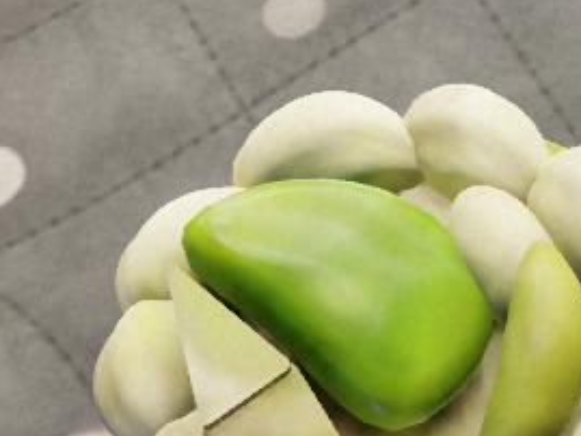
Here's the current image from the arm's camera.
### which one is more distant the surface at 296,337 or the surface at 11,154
Between the surface at 11,154 and the surface at 296,337, the one that lies farther from the camera is the surface at 11,154.

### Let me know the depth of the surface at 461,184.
The distance from the camera to the surface at 461,184 comes out to 158 mm.

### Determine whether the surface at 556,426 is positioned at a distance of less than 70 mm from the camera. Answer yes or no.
No

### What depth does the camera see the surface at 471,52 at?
From the viewpoint of this photo, the surface at 471,52 is 222 mm away.

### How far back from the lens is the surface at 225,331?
The image puts the surface at 225,331 at a depth of 143 mm.

